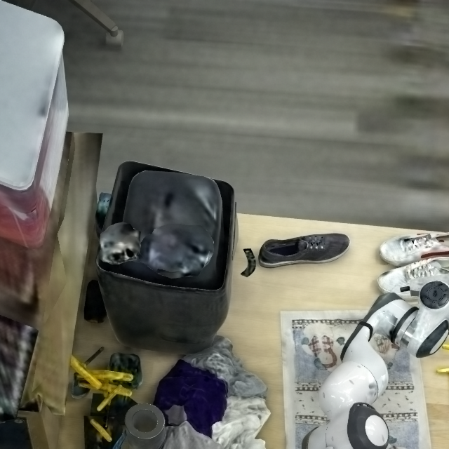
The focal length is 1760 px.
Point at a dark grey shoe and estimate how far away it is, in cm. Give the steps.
Location: (274, 257)
Edges: (259, 254), (349, 246)
Apparent size = sqrt((349 - 259)^2 + (254 - 246)^2) = 90 px
Physical size ≈ 23.5 cm
Distance from the camera = focal length * physical size / apparent size = 1760 * 23.5 / 90 = 459.6 cm
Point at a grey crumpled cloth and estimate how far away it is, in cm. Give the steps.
Location: (248, 386)
Edges: (205, 349), (262, 398)
Apparent size = sqrt((262 - 205)^2 + (398 - 349)^2) = 75 px
Physical size ≈ 18.4 cm
Distance from the camera = focal length * physical size / apparent size = 1760 * 18.4 / 75 = 431.8 cm
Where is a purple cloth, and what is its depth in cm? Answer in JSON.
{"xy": [203, 410], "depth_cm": 415.4}
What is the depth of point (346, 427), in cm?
373.8
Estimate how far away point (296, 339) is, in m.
4.377
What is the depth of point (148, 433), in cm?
406.4
